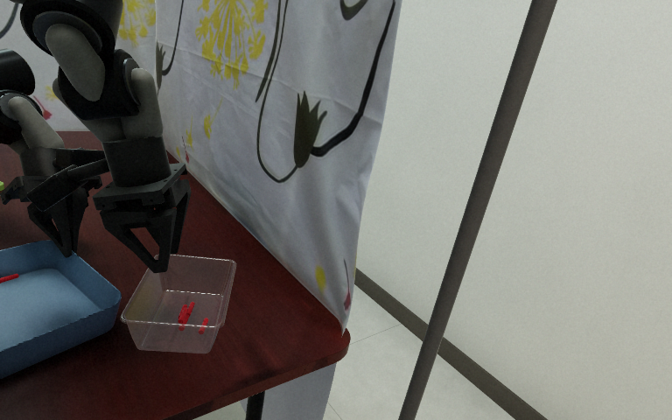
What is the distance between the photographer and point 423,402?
1.437 meters

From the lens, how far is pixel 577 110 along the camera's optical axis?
1184 mm

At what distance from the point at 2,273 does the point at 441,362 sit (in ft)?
4.867

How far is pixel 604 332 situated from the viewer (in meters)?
1.193

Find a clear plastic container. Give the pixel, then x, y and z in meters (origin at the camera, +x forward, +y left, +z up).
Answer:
(191, 282), at (0.575, 0.200, -0.100)

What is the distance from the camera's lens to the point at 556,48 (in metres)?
1.210

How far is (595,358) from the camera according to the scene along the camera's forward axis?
121.9 centimetres

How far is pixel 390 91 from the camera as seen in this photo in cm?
173.6

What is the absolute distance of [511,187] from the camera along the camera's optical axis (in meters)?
1.366

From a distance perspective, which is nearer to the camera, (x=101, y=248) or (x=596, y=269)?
(x=101, y=248)

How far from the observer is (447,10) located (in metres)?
1.481

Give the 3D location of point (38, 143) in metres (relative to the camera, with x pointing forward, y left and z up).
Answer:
(0.545, 0.389, 0.088)

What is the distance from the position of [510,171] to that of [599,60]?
390 mm

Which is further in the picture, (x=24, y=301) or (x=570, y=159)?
(x=570, y=159)

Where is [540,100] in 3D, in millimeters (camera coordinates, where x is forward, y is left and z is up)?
(1263, -619, 333)

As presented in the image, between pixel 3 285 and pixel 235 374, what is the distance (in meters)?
0.325

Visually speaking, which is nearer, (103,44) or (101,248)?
(103,44)

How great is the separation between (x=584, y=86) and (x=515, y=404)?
3.446 ft
